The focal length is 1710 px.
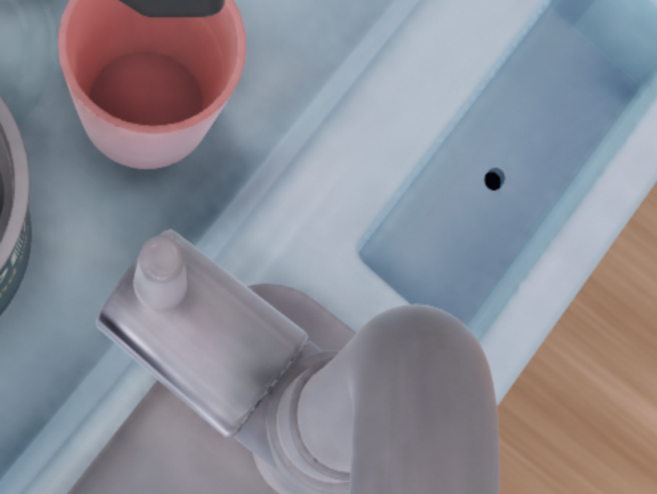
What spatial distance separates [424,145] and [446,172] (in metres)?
0.04

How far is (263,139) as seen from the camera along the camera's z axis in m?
0.43

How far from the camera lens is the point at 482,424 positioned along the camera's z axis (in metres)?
0.22

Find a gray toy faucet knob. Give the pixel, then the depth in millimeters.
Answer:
[178, 318], 321 millimeters

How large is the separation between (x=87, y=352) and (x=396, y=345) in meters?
0.21

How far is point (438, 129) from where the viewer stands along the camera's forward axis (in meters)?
0.39

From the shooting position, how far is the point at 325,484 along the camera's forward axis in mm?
318

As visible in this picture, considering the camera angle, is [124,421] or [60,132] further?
[60,132]

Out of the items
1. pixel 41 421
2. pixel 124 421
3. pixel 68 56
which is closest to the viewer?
pixel 124 421

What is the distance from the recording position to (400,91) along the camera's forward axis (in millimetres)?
389

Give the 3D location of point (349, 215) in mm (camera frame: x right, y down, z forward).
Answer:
(5, -7, 382)

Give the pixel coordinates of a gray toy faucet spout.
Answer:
[412, 377]

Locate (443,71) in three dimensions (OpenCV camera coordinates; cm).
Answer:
(2.6, -4.0, 39.1)

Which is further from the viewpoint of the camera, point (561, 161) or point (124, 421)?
point (561, 161)

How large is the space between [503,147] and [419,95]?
0.156 ft

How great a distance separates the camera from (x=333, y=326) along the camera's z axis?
366mm

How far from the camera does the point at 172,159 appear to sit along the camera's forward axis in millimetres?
422

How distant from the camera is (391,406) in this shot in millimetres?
219

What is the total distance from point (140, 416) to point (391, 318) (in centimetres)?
13.3
